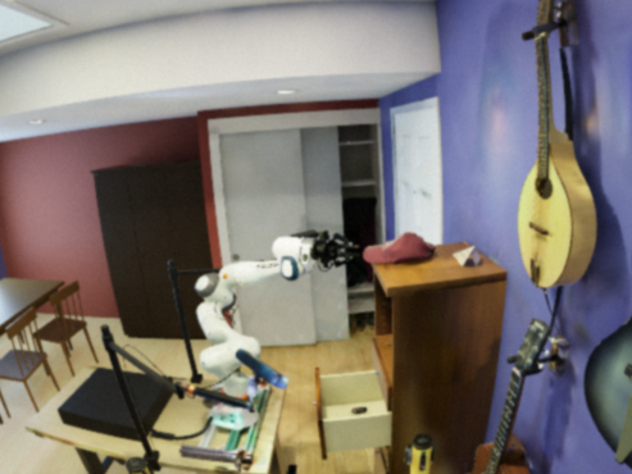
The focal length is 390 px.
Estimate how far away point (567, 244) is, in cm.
68.6
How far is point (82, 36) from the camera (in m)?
1.53
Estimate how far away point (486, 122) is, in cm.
129.2
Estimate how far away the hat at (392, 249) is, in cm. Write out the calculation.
Actual size ≈ 24.8 cm
Edge pixels: (362, 256), (429, 242)
Apparent size = √((429 − 362)² + (256 − 242)²) = 68 px
Distance = focal length × actual size ÷ apparent size = 390 × 24.8 ÷ 68 = 142.2 cm
